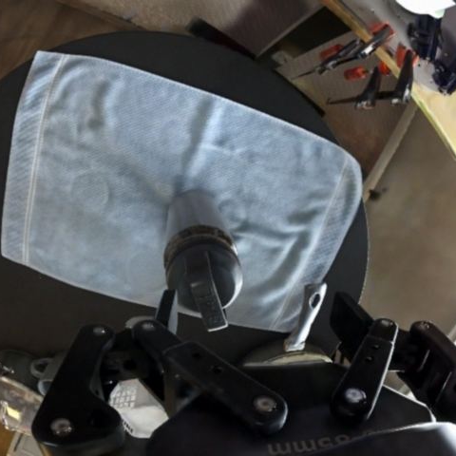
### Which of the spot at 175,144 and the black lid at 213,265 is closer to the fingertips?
the black lid at 213,265

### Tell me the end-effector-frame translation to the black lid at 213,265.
left by 2.3 centimeters, down by 1.5 centimeters, forward by 9.9 centimeters

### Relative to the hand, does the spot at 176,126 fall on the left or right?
left

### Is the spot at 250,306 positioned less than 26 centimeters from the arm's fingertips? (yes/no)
no

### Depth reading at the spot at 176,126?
45.8 centimeters

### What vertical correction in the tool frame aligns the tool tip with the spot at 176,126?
up by 13.8 centimeters

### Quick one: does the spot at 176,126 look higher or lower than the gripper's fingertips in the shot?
higher

